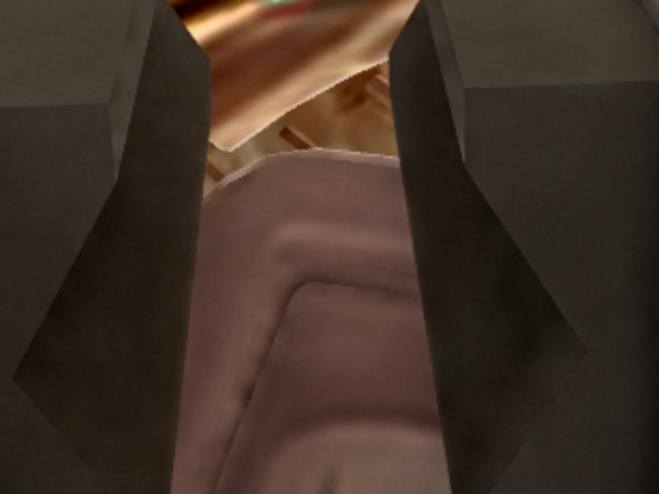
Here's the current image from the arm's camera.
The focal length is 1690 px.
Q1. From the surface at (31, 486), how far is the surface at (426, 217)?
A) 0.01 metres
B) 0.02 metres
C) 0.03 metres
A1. C) 0.03 metres

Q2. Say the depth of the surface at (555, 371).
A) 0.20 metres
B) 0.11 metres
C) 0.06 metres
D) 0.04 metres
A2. C) 0.06 metres

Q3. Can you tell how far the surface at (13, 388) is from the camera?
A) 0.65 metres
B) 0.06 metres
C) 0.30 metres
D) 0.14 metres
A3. B) 0.06 metres

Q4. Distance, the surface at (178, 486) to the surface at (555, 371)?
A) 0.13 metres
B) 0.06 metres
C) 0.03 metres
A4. B) 0.06 metres

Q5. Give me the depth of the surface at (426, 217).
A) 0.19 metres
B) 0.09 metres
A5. B) 0.09 metres

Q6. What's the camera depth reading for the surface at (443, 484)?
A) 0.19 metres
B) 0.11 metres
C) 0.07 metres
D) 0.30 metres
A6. B) 0.11 metres

